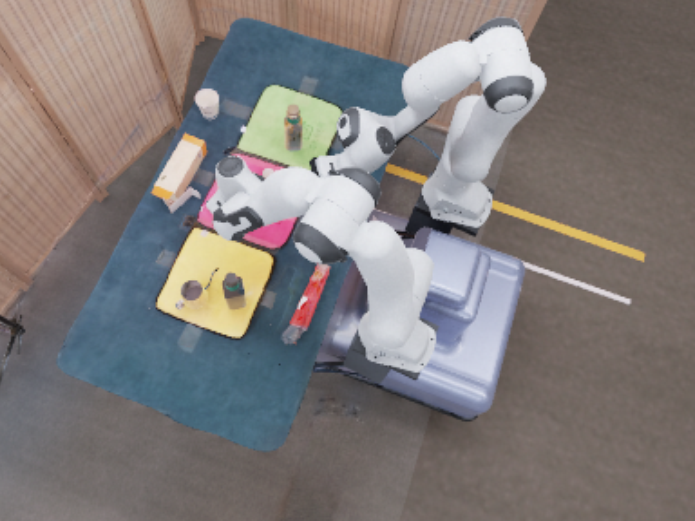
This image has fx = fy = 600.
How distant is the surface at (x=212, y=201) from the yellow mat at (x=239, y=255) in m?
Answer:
0.3m
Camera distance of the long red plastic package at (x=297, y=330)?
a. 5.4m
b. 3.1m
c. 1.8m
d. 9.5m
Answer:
c
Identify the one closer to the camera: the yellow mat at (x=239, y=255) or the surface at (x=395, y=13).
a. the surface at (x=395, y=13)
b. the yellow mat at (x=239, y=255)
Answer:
b
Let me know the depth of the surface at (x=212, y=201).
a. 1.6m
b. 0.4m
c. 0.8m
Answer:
a
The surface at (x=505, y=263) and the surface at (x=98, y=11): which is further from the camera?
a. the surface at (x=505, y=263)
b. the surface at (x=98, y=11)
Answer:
a
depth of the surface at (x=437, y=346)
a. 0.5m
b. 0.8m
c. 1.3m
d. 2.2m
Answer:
d
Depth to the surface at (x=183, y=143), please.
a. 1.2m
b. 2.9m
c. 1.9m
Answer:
c
